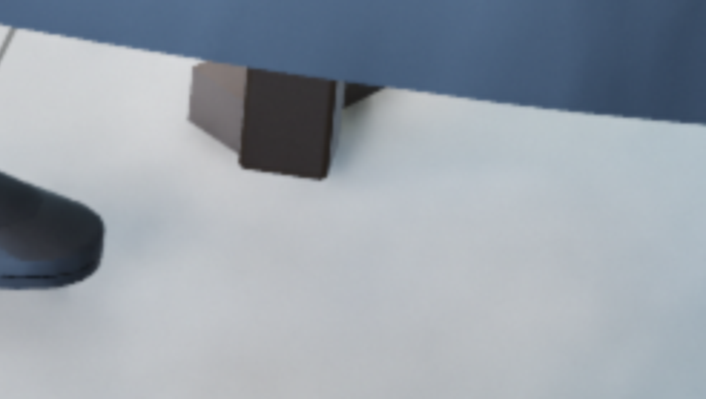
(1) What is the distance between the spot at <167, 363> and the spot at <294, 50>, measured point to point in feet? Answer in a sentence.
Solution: That's roughly 3.5 ft.
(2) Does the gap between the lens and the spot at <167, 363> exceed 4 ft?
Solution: Yes.
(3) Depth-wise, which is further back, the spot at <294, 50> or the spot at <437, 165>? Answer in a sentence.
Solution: The spot at <437, 165> lies farther out.
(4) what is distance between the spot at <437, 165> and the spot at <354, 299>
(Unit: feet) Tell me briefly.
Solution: roughly 0.5 ft
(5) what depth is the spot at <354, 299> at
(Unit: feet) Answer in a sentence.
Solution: I'd say 8.0 ft.
